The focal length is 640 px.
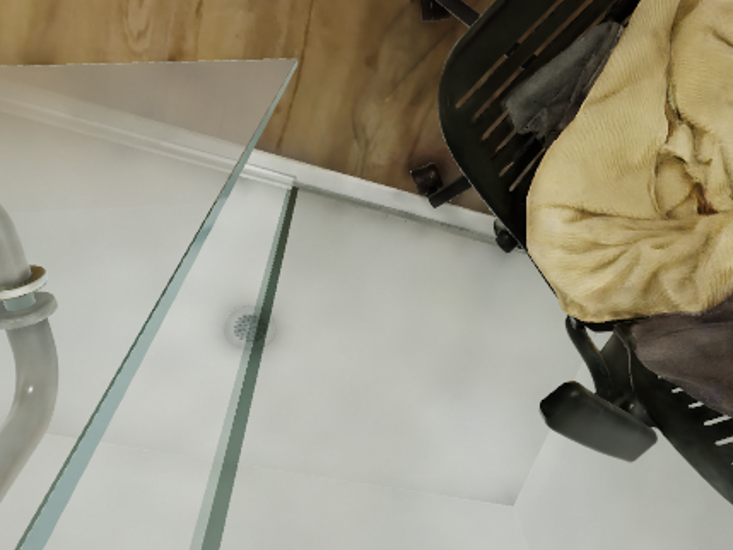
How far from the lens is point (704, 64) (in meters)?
0.696

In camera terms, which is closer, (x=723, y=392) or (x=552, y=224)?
(x=723, y=392)

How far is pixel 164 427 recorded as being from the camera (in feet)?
4.997

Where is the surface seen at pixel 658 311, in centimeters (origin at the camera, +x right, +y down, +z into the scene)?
(36.7, 4.6, 76.3)

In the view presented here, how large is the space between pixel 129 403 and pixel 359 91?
2.798 ft

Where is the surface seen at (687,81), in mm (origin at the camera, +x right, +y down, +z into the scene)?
(385, -233, 714)

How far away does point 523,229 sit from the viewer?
80.3 cm

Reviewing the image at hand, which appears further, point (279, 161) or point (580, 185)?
point (279, 161)

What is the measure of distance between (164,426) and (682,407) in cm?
118.6

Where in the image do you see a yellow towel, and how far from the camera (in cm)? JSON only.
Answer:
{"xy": [708, 122], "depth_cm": 70.2}

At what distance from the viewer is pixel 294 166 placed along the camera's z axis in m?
1.263

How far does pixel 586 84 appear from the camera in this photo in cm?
74.6

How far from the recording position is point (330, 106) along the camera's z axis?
1.226m

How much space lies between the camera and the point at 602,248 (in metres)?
0.752

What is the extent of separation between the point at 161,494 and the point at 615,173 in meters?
1.173

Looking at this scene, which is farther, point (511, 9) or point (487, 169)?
point (487, 169)

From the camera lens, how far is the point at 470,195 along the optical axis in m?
1.308

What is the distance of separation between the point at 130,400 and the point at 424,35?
1001 millimetres
